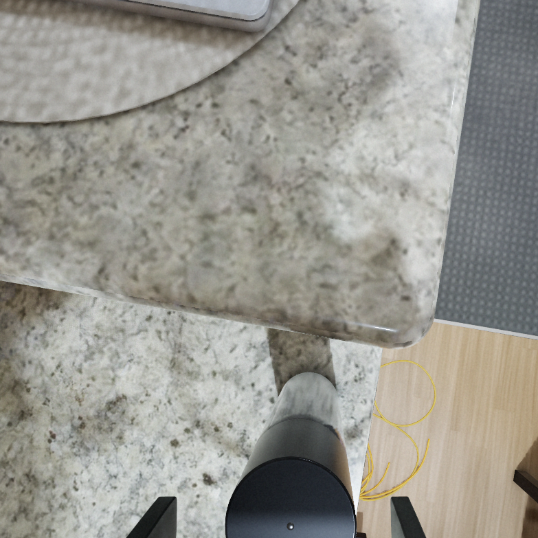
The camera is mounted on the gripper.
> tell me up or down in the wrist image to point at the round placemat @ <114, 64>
Up.
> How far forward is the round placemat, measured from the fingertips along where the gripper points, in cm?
3.2 cm.
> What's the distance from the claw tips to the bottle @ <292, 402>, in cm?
6.5 cm.
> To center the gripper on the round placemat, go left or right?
Left.
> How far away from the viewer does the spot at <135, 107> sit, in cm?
21.0 cm.
